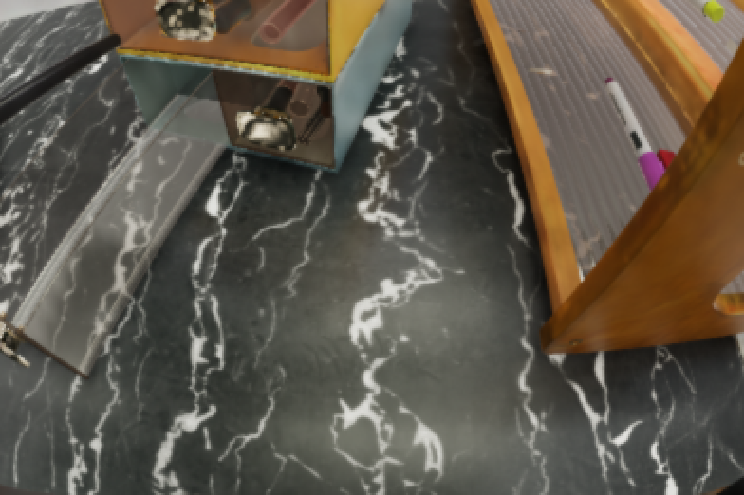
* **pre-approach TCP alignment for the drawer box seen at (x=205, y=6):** 0.075 m left / 0.148 m up
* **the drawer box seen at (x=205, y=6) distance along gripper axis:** 0.135 m
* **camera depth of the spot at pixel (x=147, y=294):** 0.229 m
